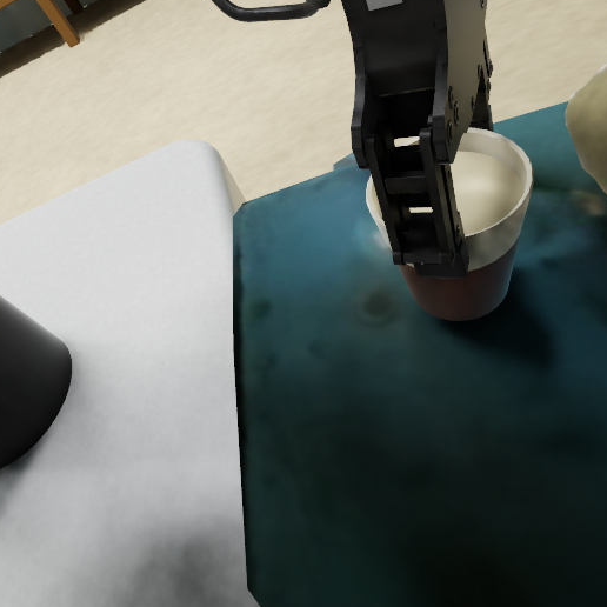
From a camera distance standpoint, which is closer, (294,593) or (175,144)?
(294,593)

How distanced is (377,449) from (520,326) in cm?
9.1

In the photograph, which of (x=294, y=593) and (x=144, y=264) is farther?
(x=144, y=264)

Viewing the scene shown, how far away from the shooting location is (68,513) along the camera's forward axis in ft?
1.166

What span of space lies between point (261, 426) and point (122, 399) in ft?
0.595

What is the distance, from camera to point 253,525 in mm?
237

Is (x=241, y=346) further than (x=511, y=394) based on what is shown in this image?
Yes

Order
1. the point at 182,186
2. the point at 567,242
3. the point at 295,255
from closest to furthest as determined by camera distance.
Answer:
the point at 567,242 → the point at 295,255 → the point at 182,186

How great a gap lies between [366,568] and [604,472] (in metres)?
0.100

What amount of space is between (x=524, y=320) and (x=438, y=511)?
98 millimetres

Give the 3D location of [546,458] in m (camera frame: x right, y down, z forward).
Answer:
(0.097, 0.061, 0.219)

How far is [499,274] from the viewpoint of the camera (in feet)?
0.706

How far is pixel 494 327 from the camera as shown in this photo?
0.832ft

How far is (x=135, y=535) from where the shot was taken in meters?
0.333

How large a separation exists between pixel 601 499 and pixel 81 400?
1.172ft

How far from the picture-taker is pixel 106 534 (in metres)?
0.339

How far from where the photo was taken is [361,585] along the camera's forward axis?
0.214m

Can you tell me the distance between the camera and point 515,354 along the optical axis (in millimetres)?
244

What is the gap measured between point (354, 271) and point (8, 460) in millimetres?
317

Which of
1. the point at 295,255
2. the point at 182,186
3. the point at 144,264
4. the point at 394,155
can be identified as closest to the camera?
the point at 394,155

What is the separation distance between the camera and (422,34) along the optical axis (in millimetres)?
125

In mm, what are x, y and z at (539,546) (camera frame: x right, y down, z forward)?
(87, 89, 204)

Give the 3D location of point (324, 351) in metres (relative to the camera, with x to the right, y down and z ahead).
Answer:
(0.010, 0.024, 0.274)
